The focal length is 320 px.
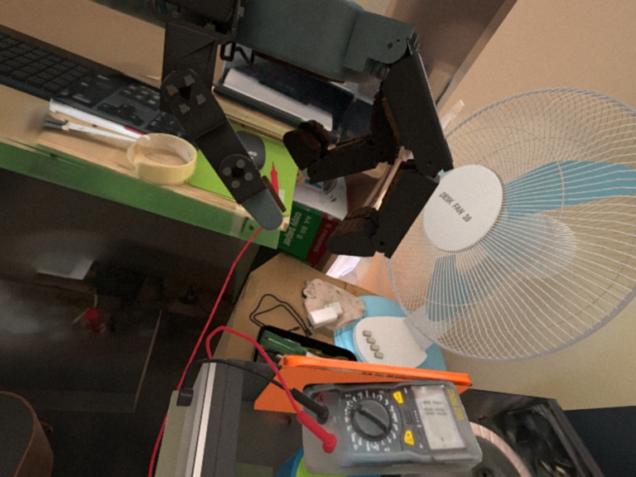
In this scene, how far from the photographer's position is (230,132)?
145 millimetres

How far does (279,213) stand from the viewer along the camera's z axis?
0.17 m

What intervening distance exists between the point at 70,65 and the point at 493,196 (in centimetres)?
65.3

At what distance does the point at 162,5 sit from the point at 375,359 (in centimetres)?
61.5

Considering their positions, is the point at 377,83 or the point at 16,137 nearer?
the point at 16,137

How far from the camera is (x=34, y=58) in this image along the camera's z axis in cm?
47.5

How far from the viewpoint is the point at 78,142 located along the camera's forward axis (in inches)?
16.53

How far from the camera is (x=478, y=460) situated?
24.7 cm

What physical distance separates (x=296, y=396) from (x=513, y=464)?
9.49 inches

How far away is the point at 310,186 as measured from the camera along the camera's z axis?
76.5cm

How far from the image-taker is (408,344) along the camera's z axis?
2.291 feet

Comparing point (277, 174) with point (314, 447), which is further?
point (277, 174)

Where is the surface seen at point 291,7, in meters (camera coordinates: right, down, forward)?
(-0.011, -0.097, 0.136)

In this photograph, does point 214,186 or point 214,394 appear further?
point 214,186

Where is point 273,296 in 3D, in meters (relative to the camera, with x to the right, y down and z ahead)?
(-0.094, 0.123, 0.684)

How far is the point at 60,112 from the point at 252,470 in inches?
19.27

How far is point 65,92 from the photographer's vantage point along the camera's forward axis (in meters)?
0.46
